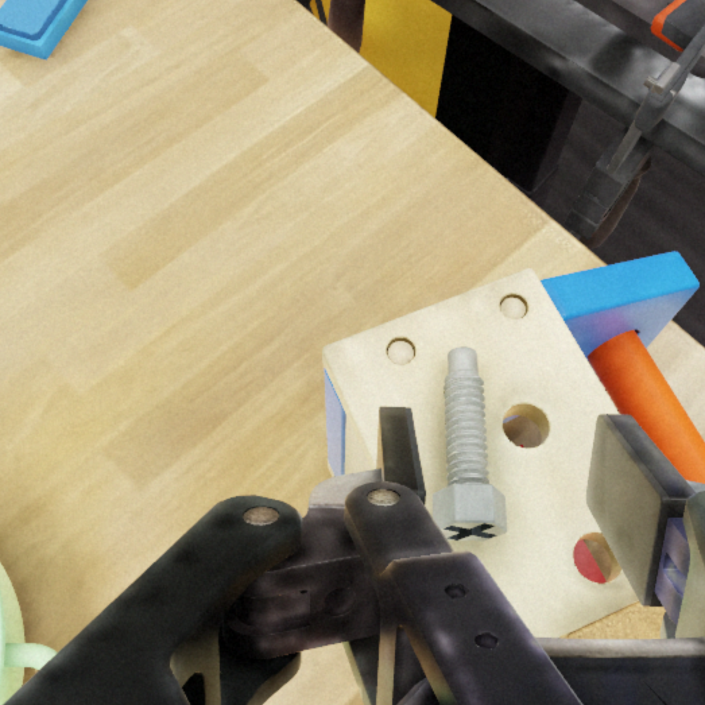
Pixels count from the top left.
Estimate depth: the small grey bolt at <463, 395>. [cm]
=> Maybe 21.1 centimetres.
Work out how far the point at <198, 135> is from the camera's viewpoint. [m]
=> Depth: 0.411 metres.
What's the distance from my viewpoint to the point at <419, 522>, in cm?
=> Roughly 11.2 centimetres from the viewpoint.
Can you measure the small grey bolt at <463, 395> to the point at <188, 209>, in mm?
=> It comes to 227 millimetres.
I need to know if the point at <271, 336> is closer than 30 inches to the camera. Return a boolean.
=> true
